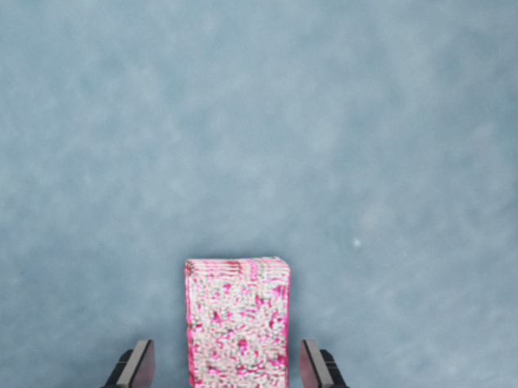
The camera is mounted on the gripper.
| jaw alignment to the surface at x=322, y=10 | Right: 4.9 cm, up: 17.5 cm. |
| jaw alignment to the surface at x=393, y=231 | Right: 10.0 cm, up: 6.0 cm. |
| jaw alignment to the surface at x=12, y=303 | Left: 13.9 cm, up: 1.2 cm. |
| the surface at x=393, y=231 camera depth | 19.7 cm. |
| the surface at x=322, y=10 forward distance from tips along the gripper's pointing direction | 3.4 cm. |
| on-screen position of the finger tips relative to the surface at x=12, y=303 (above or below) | Below. |
